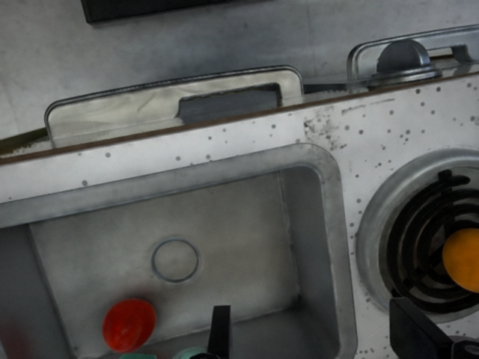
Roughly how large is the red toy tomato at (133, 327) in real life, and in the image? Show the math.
Physical size ≈ 4.1 cm
Edge pixels: (106, 314), (150, 336)
Size in the image = √((150 − 106)² + (336 − 314)²) = 49 px
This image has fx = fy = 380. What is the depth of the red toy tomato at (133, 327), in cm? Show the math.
Distance from the camera = focal length × physical size ÷ size in the image = 380 × 4.1 ÷ 49 = 31.8 cm
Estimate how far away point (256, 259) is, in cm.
33.7
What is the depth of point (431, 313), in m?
0.285
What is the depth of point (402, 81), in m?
0.282
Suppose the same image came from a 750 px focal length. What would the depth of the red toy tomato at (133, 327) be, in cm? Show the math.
Distance from the camera = focal length × physical size ÷ size in the image = 750 × 4.1 ÷ 49 = 62.8 cm
